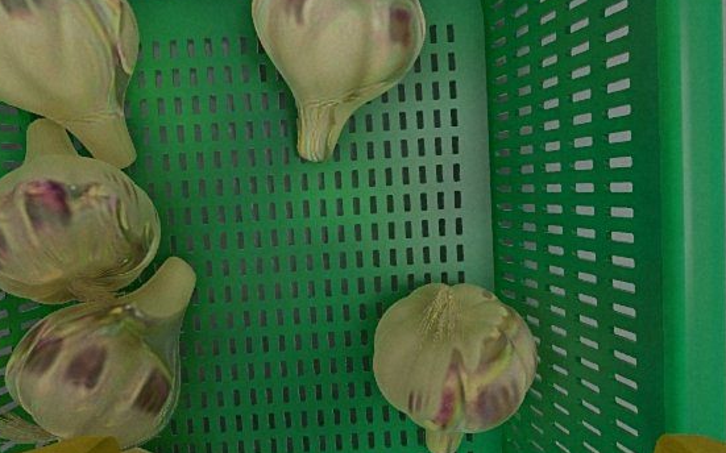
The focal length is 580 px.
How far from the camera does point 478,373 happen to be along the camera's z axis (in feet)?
0.650

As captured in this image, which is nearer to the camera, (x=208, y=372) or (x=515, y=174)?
(x=515, y=174)

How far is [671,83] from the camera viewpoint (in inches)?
5.97

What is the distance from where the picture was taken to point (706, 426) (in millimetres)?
157

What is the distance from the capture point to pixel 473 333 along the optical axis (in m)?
0.206

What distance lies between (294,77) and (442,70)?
73mm

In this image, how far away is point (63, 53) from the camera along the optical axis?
19.7cm

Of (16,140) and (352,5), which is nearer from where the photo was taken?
(352,5)

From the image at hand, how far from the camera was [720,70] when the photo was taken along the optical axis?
15.1 cm

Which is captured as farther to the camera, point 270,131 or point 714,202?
point 270,131

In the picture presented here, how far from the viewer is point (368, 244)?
25.7 centimetres

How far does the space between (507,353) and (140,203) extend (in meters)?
0.145

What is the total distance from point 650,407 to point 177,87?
0.705 ft

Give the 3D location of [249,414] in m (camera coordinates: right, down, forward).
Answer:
(-0.051, 0.085, 0.262)

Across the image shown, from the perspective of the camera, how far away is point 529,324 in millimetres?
232

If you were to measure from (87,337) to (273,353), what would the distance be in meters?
0.081

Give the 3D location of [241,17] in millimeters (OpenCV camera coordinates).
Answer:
(-52, -89, 249)

